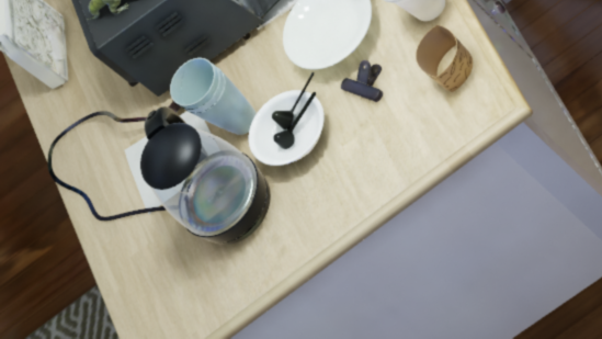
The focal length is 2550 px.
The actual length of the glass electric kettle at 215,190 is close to 0.23 meters.
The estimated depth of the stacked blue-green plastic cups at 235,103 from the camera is 4.28 meters.
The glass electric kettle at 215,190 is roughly 0.15 meters across.
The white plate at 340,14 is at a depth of 4.33 meters.
